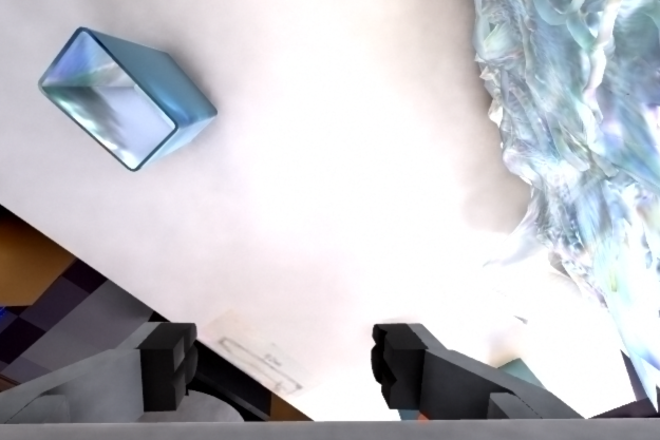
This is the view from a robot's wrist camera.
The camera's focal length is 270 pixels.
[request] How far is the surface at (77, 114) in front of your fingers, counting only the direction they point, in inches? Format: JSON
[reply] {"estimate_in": 1.2}
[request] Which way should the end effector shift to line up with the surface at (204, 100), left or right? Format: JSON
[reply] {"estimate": "left"}
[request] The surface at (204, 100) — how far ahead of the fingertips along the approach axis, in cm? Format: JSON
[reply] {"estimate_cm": 8.0}
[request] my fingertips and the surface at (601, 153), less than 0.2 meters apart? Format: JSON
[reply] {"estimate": true}
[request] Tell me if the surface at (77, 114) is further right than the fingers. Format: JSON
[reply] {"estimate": false}
